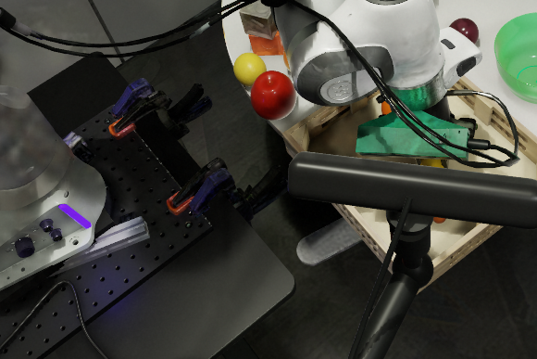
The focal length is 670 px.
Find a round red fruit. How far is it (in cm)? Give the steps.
Location: (281, 95)
Edge pixels: (273, 70), (273, 120)
Apparent span = 120 - 70 = 50 px
Real span: about 8.0 cm
Distance = focal length * real span / apparent span = 670 * 8.0 / 50 = 107.2 cm
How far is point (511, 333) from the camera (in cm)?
156.7
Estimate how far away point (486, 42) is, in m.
1.14
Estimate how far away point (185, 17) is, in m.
2.27
